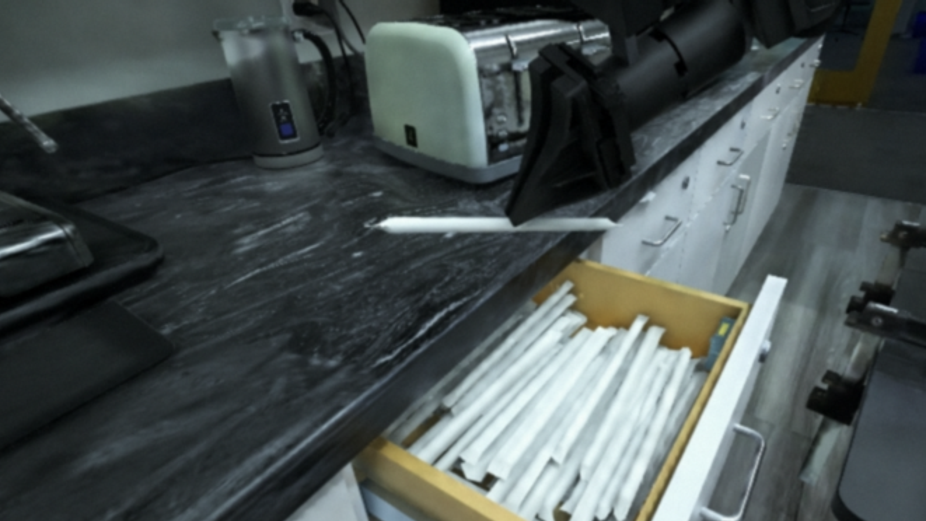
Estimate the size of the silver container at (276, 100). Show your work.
True size ~ 14.4 cm
Edge pixels: (237, 97), (334, 64)
Apparent size = sqrt((334 - 237)**2 + (97 - 64)**2) = 102 px
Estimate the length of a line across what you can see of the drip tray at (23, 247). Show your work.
True size ~ 5.0 cm
Edge pixels: (3, 229), (23, 291)
Apparent size = sqrt((23 - 3)**2 + (291 - 229)**2) = 65 px
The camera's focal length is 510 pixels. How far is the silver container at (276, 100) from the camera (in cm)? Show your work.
Depth = focal length * true size / apparent size = 510 * 14.4 / 102 = 72.0 cm
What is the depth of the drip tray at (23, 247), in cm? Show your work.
Depth = focal length * true size / apparent size = 510 * 5.0 / 65 = 39.2 cm
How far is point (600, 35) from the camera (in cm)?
68.1
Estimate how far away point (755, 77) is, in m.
1.133
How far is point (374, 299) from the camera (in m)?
0.433
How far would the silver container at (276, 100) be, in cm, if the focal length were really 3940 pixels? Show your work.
Depth = focal length * true size / apparent size = 3940 * 14.4 / 102 = 556.2 cm
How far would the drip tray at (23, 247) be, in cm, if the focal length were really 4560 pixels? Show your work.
Depth = focal length * true size / apparent size = 4560 * 5.0 / 65 = 350.8 cm
